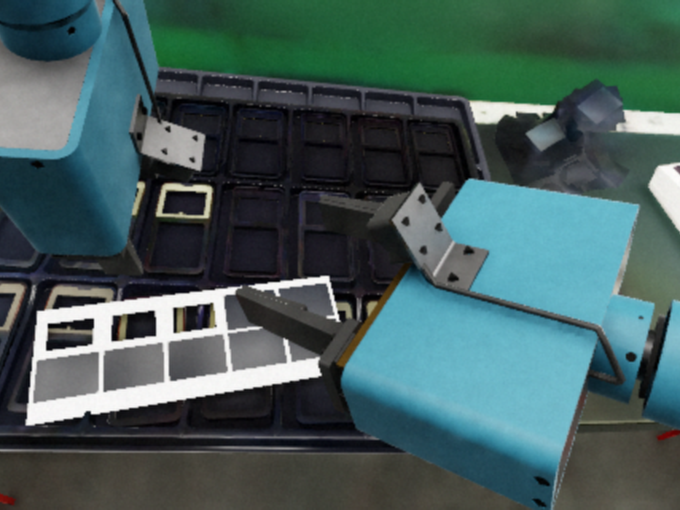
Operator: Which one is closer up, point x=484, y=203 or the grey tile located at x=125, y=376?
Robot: point x=484, y=203
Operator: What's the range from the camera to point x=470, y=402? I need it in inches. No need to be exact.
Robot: 7 inches
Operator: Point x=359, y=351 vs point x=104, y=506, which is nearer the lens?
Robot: point x=359, y=351
